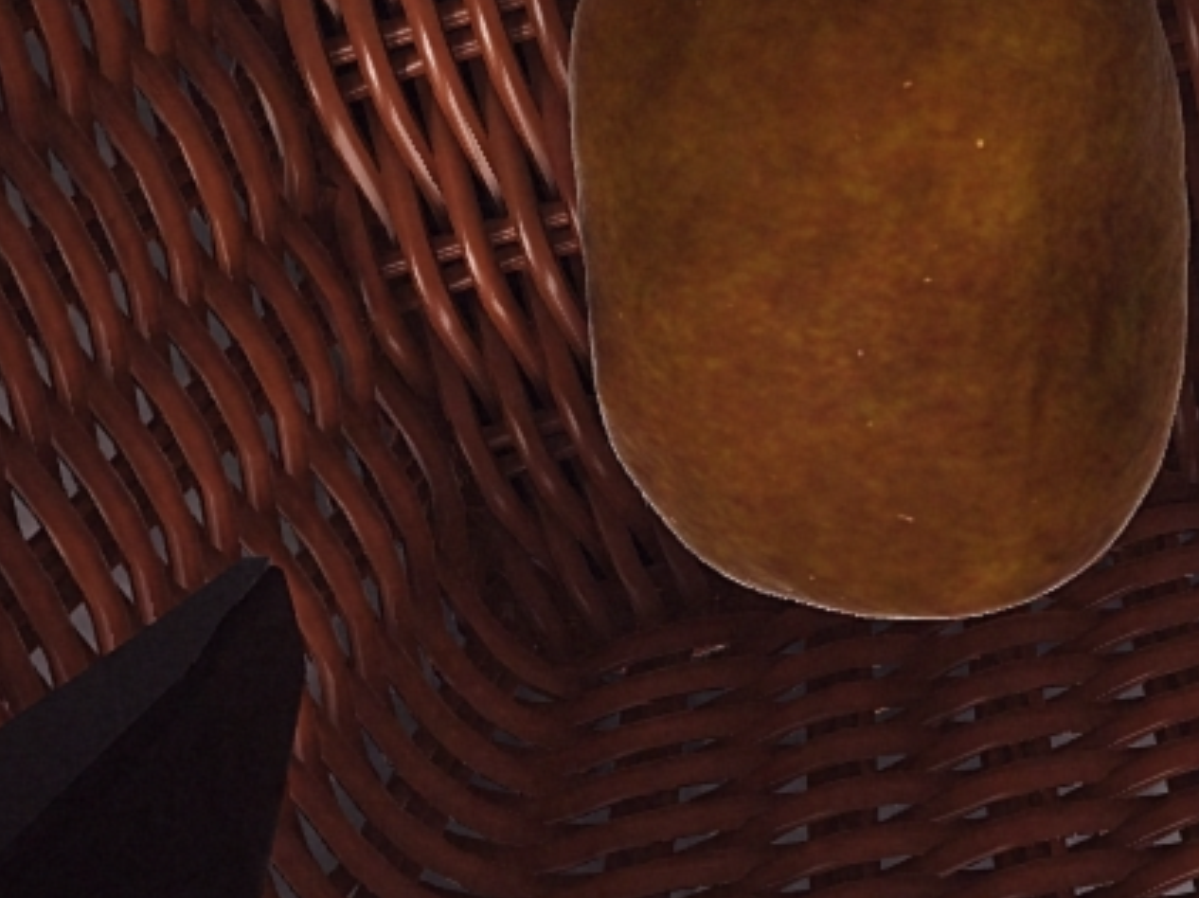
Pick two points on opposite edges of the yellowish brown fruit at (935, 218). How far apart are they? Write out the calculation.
Actual size ≈ 5.3 cm
Endpoints: (582, 252), (1187, 195)
Size in the image = √((1187 - 582)² + (252 - 195)²) = 608 px
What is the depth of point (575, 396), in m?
0.205
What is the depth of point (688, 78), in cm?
15.4
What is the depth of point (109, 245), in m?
0.172
